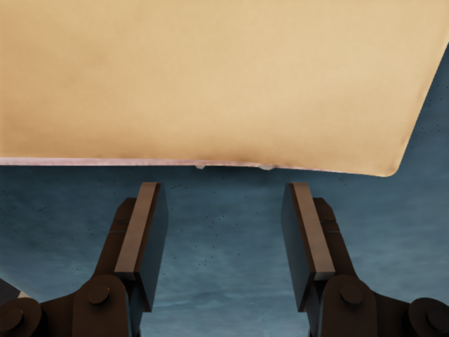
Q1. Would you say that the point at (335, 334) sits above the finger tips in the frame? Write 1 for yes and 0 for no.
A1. 0.

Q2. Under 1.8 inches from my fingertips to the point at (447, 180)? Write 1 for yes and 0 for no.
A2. 0

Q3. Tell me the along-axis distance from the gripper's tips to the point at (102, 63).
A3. Estimated 0.3 inches.

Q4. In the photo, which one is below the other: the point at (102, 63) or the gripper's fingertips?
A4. In the photo, the gripper's fingertips are below the point at (102, 63).

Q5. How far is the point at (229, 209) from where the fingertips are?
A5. I estimate 1.3 inches.

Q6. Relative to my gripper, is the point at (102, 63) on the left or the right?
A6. Left, judging by the image.

